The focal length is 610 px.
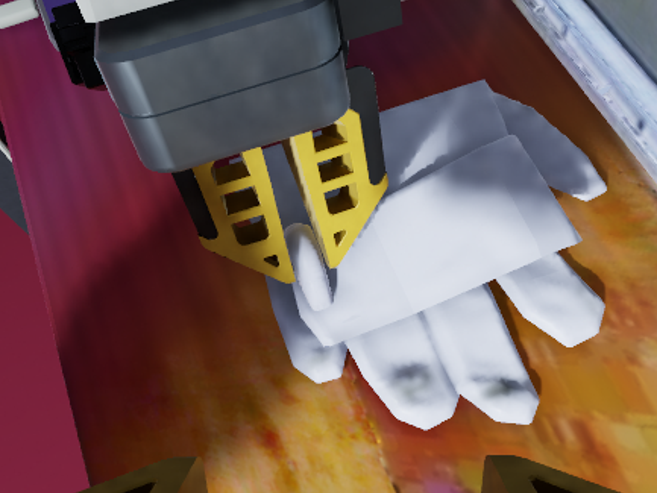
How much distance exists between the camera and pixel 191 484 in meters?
0.08

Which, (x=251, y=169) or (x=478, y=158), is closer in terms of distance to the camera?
(x=251, y=169)

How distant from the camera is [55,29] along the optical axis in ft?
0.57

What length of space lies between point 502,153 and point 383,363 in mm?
86

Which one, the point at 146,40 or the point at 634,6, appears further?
the point at 634,6

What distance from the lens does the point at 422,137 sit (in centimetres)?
24.6

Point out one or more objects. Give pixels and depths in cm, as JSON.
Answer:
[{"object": "white charging cable", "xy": [9, 14], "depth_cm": 29.3}]

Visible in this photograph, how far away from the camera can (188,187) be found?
175 millimetres

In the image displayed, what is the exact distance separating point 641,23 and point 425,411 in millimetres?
181

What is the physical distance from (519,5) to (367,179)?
0.15 meters

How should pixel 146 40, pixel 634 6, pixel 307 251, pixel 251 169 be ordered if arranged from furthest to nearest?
1. pixel 634 6
2. pixel 307 251
3. pixel 251 169
4. pixel 146 40

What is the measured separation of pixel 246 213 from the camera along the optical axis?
18.5 centimetres

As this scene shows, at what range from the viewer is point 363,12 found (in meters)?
0.11

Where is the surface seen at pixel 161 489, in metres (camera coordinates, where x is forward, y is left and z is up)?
(0.078, 0.022, -0.031)

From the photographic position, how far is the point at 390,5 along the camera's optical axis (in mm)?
107

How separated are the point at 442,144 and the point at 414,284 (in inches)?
2.50

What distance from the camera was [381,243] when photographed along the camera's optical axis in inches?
8.62

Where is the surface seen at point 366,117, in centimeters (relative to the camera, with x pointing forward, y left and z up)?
(17.9, -1.1, 3.8)
